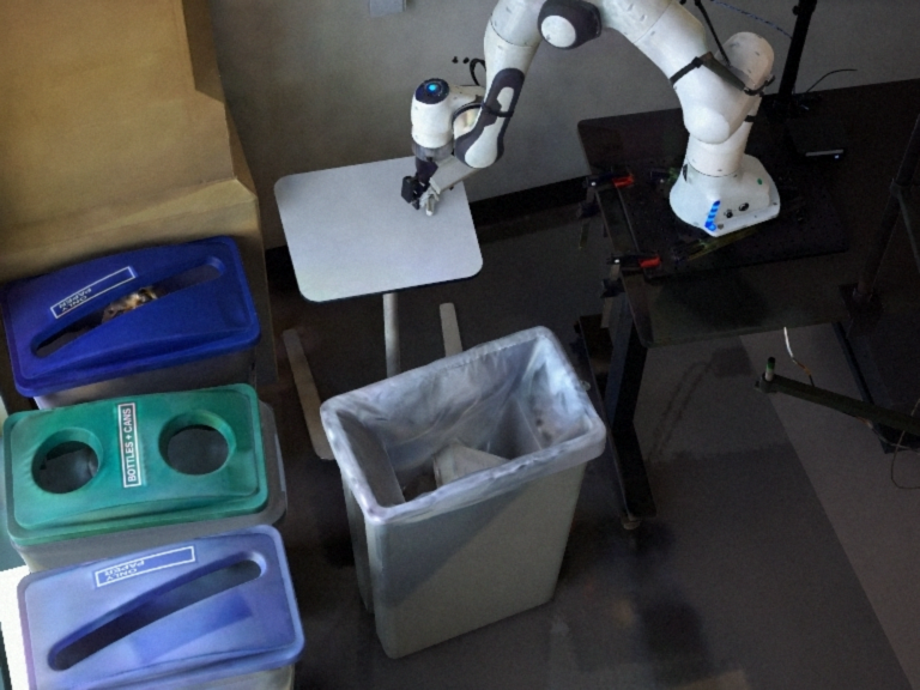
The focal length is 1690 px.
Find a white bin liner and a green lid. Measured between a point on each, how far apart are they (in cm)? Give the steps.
White bin liner: at (483, 392), depth ≈ 334.4 cm
Green lid: at (129, 435), depth ≈ 329.2 cm
Offset across the image ≈ 69.2 cm
Depth offset = 334.4 − 329.2 = 5.2 cm
Total distance = √(offset across the image² + depth offset²) = √(69.2² + 5.2²) = 69.4 cm
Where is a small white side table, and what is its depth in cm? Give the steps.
Pixel: (363, 230)
Opposite edges: (298, 286), (477, 241)
Apparent span = √((477 − 298)² + (286 − 241)²) = 185 px
True span ≈ 40.2 cm
Distance = focal length × true span / apparent span = 1690 × 40.2 / 185 = 367.2 cm
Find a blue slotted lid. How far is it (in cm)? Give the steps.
Pixel: (151, 328)
Opposite edges: (7, 340), (248, 287)
Apparent span = √((248 − 7)² + (340 − 287)²) = 247 px
True span ≈ 50.8 cm
Distance = focal length × true span / apparent span = 1690 × 50.8 / 247 = 347.6 cm
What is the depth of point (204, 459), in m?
3.441
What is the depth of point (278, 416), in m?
4.144
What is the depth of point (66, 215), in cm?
351.9
